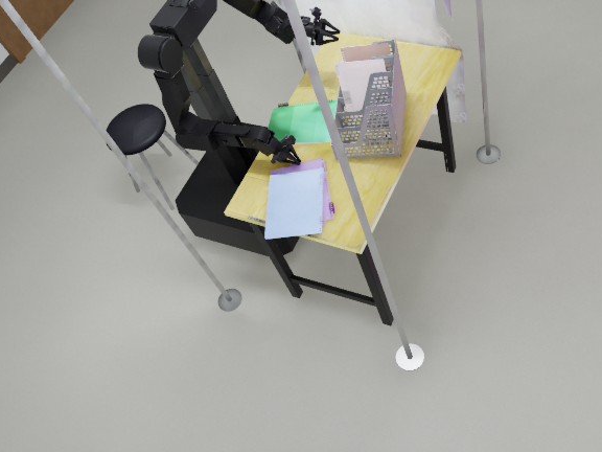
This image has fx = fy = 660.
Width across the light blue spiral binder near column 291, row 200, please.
0.21 meters
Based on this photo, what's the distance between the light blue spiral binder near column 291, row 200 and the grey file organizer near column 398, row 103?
0.53 meters
